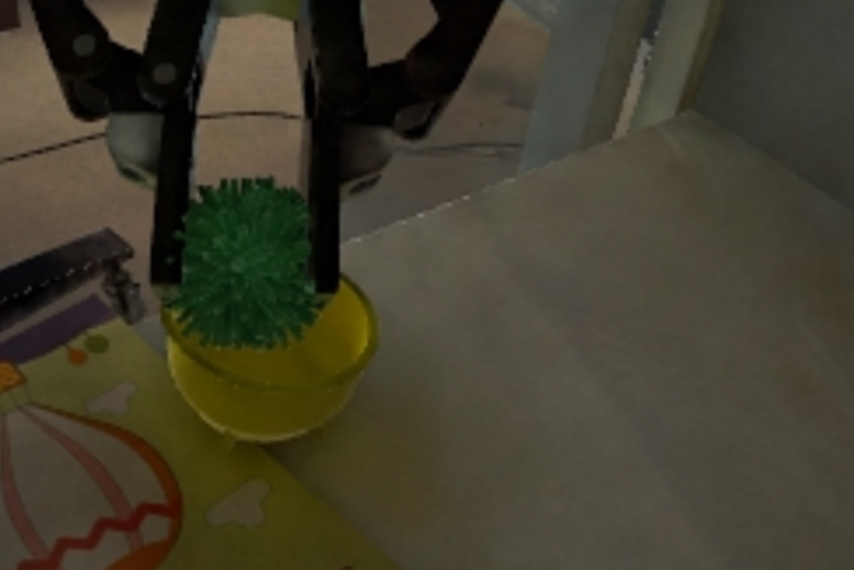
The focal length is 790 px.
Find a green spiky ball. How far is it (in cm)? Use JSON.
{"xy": [239, 246], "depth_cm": 15.7}
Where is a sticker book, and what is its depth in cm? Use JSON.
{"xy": [1, 470], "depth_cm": 20.2}
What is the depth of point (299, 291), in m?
0.16
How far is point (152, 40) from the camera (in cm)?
16.5
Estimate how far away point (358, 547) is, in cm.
19.4
